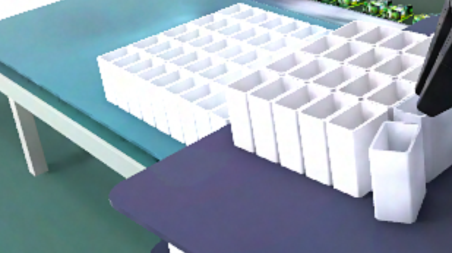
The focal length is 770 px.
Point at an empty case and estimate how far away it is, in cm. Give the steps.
Position in the image: (397, 202)
Edges: (394, 121), (400, 222)
Apparent size = sqrt((400 - 394)^2 + (222 - 121)^2) = 101 px
Real size ≈ 6.0 cm
Distance from the camera = focal length * real size / apparent size = 770 * 6.0 / 101 = 45.7 cm
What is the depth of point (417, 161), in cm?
45.6
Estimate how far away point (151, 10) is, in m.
1.043
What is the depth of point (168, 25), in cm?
98.1
